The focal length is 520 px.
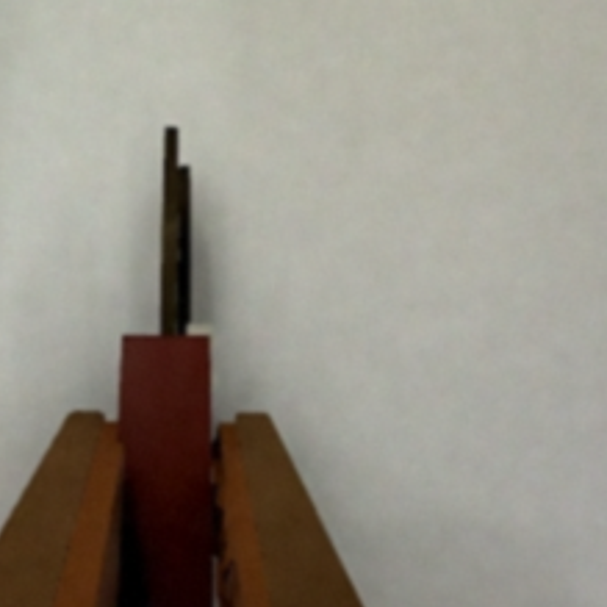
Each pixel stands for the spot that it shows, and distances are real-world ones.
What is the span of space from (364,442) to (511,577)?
0.092 ft

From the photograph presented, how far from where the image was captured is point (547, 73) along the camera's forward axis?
122 millimetres

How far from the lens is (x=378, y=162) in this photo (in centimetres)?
10.4

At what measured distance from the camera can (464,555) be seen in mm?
82

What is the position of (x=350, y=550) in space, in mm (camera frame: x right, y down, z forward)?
(5, 37, 78)

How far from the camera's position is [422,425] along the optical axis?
8.8 centimetres

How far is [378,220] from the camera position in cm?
9.9

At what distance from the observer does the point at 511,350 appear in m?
0.097

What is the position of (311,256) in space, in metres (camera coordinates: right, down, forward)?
(-0.001, -0.008, 0.093)

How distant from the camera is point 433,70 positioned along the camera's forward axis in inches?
4.54

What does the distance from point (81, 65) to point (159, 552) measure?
0.089 m

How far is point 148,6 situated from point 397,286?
0.245 ft

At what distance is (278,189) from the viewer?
0.096 meters

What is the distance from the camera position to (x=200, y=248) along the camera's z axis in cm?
8.8

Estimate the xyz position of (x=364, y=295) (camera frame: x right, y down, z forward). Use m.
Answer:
(0.008, -0.001, 0.093)
